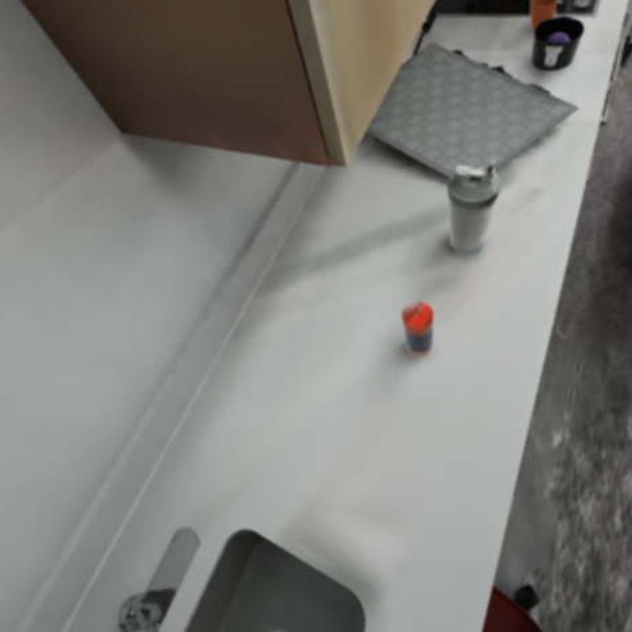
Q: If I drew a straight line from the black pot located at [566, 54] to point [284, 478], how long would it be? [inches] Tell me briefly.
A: It's about 48.0 inches.
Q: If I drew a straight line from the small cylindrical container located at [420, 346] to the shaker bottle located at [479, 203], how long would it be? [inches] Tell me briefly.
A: It's about 11.0 inches.
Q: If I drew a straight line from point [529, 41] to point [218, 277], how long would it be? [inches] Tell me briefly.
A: It's about 44.0 inches.
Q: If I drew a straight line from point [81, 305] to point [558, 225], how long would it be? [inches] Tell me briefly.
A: It's about 36.4 inches.
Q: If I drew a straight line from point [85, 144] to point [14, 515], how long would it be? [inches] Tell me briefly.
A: It's about 21.2 inches.
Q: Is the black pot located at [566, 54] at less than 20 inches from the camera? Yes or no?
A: No
